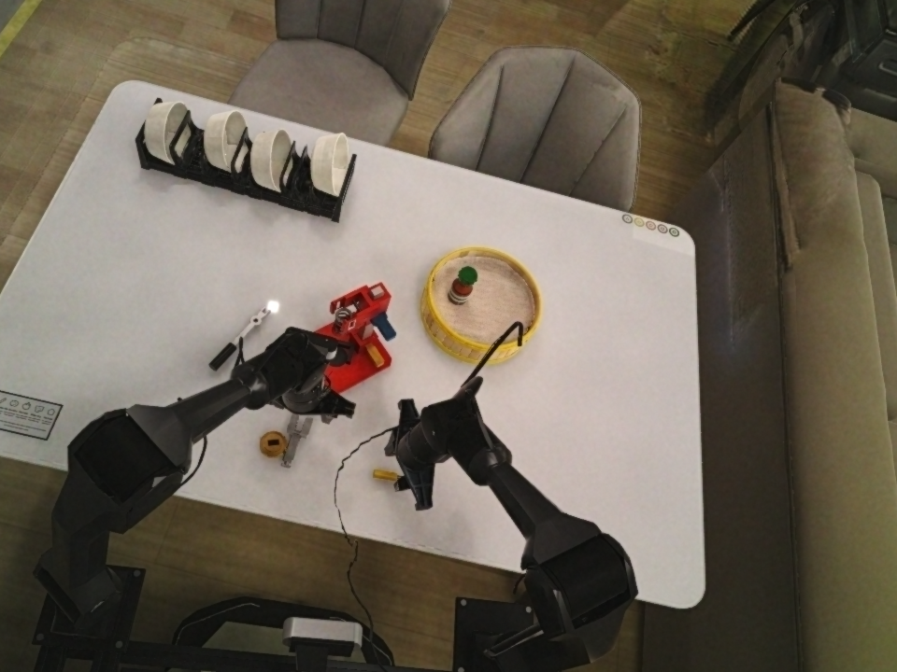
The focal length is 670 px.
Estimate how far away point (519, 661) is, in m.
0.84
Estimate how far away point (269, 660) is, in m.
0.99
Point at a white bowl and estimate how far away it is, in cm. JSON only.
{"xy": [329, 165], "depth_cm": 119.0}
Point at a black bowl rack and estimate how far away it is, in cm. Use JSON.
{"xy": [297, 187], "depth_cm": 128.7}
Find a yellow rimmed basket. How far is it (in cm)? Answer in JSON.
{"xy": [466, 355], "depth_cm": 119.7}
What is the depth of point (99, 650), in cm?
92.4
